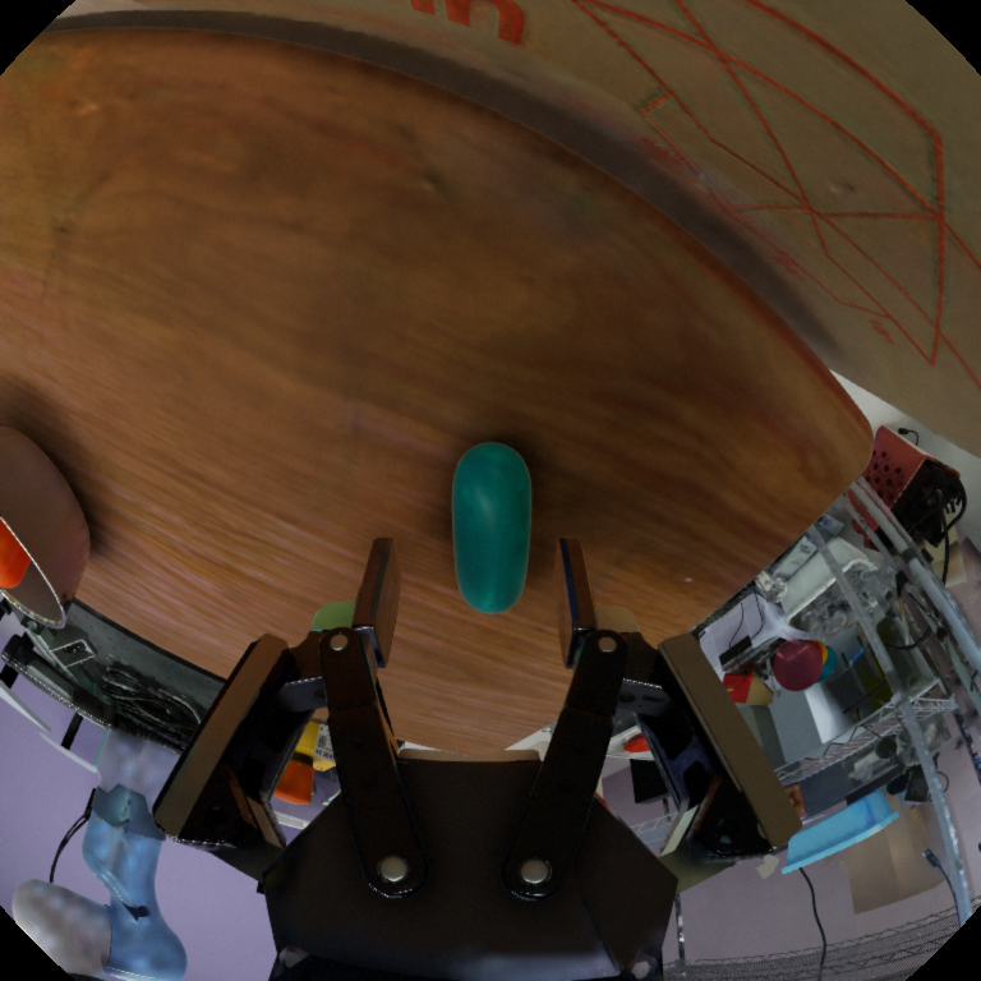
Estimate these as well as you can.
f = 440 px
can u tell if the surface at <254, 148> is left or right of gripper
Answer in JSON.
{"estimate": "left"}

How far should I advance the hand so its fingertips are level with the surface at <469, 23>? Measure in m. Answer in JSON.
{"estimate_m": 0.022}

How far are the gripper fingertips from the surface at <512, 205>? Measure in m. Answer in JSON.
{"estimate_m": 0.107}

